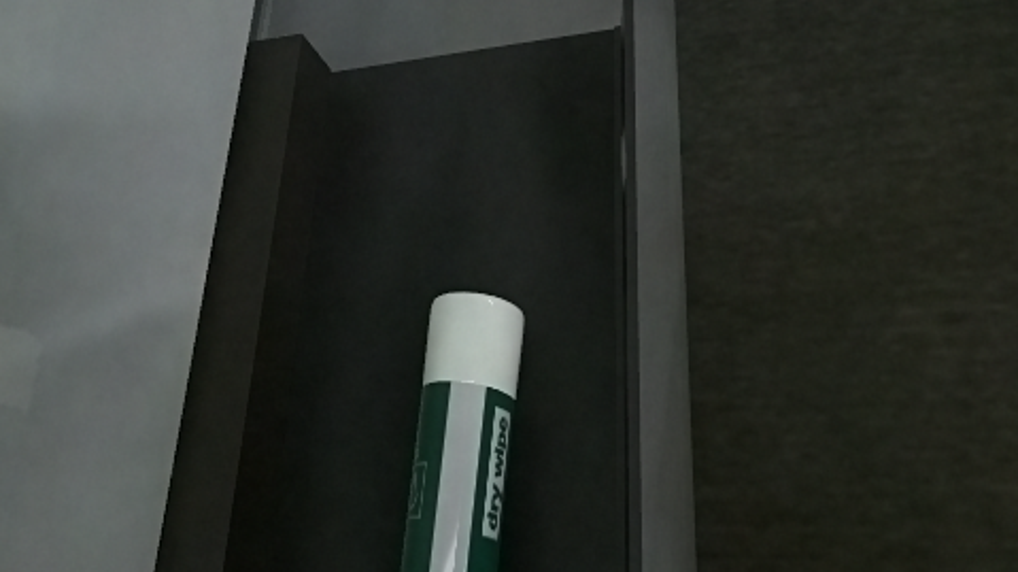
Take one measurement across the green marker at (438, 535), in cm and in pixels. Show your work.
Actual size ~ 1.5 cm
Edge pixels: (405, 531), (499, 543)
Apparent size = sqrt((499 - 405)**2 + (543 - 531)**2) = 95 px
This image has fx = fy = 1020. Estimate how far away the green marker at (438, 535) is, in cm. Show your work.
Depth = focal length * actual size / apparent size = 1020 * 1.5 / 95 = 16.1 cm
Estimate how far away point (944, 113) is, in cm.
113.0
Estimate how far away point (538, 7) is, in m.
0.509
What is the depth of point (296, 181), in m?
0.211
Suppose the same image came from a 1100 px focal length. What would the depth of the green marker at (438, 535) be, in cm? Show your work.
Depth = focal length * actual size / apparent size = 1100 * 1.5 / 95 = 17.4 cm
